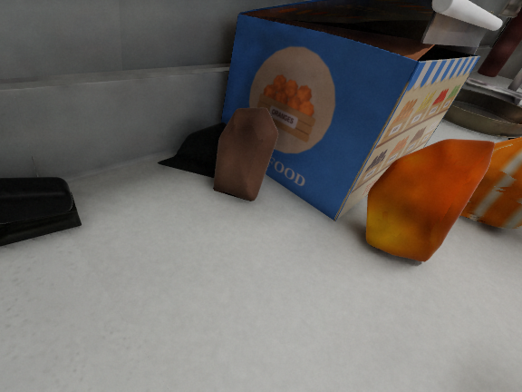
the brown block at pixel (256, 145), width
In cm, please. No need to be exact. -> 6cm
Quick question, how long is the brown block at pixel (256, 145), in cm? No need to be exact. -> 10cm
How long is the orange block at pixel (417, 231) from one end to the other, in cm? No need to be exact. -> 11cm
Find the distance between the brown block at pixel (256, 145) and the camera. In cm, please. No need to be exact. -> 29cm
